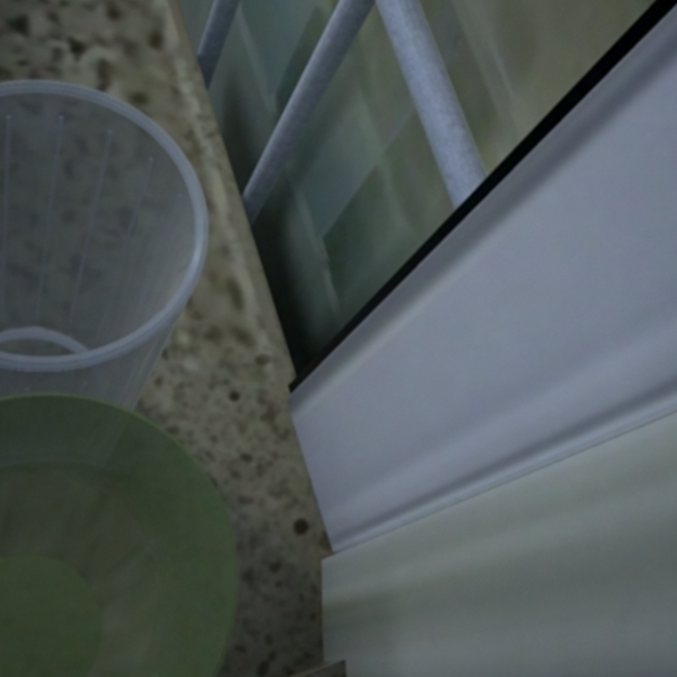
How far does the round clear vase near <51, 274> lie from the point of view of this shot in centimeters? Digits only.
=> 43.2
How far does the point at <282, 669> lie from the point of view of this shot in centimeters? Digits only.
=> 50.2
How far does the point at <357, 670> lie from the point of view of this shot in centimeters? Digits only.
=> 46.1
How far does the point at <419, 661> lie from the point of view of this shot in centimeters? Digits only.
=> 39.2
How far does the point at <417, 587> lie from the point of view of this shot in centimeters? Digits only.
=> 39.7
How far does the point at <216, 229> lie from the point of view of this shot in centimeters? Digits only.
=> 56.3
